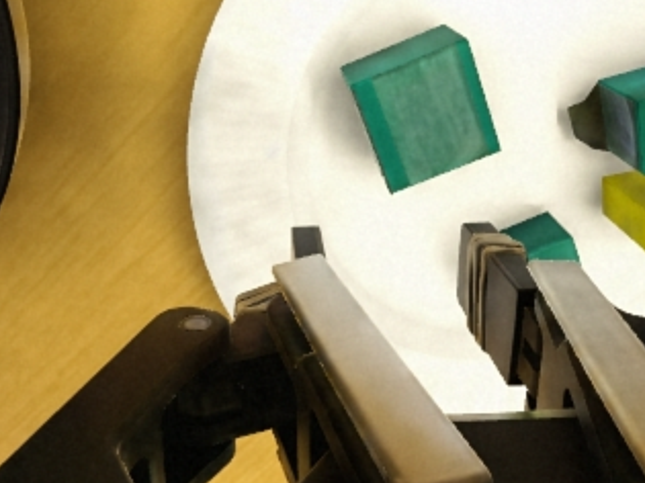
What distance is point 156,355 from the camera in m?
0.11

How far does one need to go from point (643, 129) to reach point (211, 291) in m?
0.16

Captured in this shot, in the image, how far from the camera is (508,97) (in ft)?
0.80

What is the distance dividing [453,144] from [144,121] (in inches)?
4.09

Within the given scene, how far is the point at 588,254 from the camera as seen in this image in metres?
0.28

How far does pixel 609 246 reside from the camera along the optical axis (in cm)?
27.4

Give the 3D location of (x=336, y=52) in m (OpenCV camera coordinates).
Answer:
(0.005, -0.063, 0.228)

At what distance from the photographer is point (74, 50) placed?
0.22m

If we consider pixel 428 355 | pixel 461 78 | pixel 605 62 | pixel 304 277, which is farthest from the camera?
pixel 428 355

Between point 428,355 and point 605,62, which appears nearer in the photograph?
point 605,62

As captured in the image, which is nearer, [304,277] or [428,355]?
[304,277]

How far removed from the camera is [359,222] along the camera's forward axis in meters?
0.26

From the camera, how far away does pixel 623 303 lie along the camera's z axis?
0.28 metres

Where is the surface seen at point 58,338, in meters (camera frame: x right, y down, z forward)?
(-0.103, 0.037, 0.271)

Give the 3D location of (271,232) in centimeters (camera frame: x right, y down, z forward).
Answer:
(-1.8, -0.4, 24.1)

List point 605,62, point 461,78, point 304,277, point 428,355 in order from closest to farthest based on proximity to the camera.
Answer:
point 304,277 < point 461,78 < point 605,62 < point 428,355

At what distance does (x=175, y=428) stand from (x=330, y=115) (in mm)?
142

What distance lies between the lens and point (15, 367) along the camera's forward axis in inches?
10.84

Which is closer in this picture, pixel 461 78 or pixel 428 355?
pixel 461 78

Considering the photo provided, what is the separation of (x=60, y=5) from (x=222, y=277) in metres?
0.10

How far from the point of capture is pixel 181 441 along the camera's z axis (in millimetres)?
123

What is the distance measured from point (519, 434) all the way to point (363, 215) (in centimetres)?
16.4

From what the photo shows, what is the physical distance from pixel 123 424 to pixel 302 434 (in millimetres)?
28
